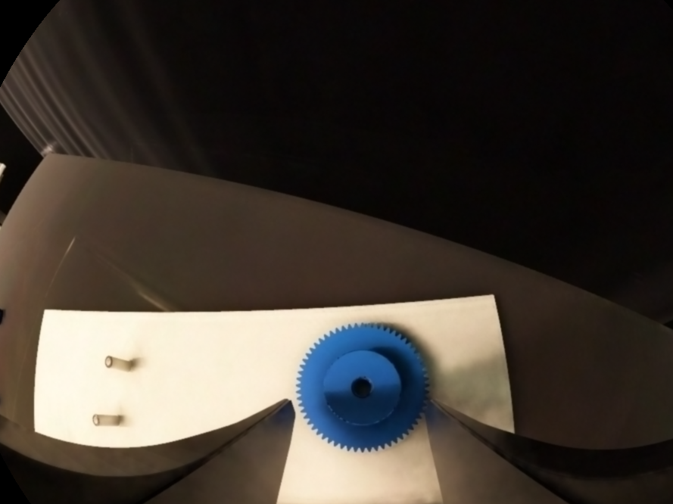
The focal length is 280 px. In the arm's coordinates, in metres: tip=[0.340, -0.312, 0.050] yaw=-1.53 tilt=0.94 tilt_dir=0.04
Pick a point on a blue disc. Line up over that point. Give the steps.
Blue disc: pixel (338, 392)
Going straight down, the gripper lands at: (360, 407)
Offset right in the picture ≈ -0.009 m
Offset up in the picture ≈ 0.006 m
Picture right, in the arm's axes = (cos(yaw), sin(yaw)) = (cos(-1.53), sin(-1.53)) = (0.041, -0.999)
Picture up, in the arm's axes = (-sin(yaw), cos(yaw)) = (0.999, 0.041)
Move = offset right × picture right + offset up × picture up = -0.009 × (0.041, -0.999) + 0.006 × (0.999, 0.041) = (0.006, 0.009) m
New position = tip + move = (0.340, -0.312) + (0.006, 0.009) = (0.346, -0.303) m
Distance to move = √(0.006² + 0.009²) = 0.011 m
Lined up already (within 0.02 m)? 0.011 < 0.02, so yes
